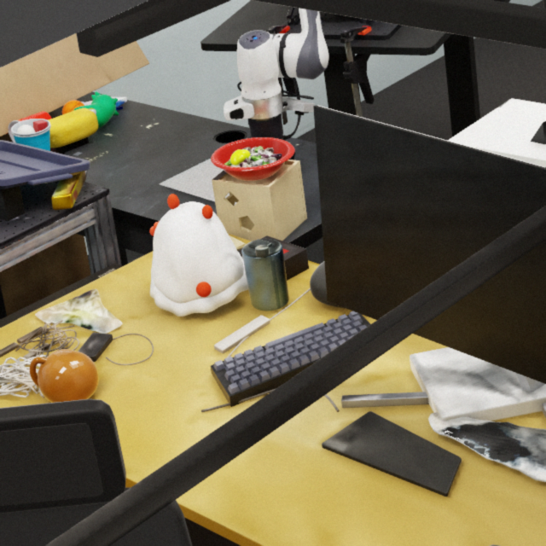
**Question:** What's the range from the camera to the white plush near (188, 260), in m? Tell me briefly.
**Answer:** The white plush near (188, 260) sits about 3.45 m away.

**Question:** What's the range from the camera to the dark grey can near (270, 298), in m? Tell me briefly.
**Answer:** The dark grey can near (270, 298) sits about 3.48 m away.

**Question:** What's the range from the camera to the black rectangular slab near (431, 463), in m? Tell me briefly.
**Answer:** The black rectangular slab near (431, 463) sits about 2.94 m away.

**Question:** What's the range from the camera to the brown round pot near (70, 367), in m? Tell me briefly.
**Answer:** The brown round pot near (70, 367) sits about 3.23 m away.

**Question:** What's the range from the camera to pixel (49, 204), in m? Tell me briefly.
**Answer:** Pixel (49, 204) sits about 3.94 m away.

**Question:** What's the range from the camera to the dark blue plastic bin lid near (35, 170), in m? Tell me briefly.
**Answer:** The dark blue plastic bin lid near (35, 170) sits about 3.99 m away.

